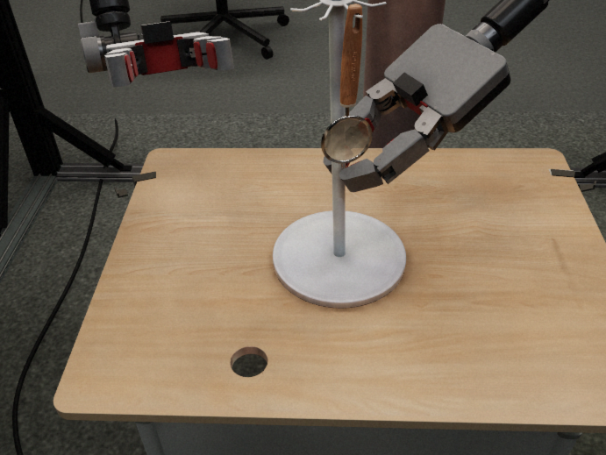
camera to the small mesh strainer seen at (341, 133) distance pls 824 mm
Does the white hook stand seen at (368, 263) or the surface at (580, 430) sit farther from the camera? The white hook stand seen at (368, 263)
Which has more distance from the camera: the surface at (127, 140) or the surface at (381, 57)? The surface at (127, 140)
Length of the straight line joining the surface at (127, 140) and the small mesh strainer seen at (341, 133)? 1718 mm
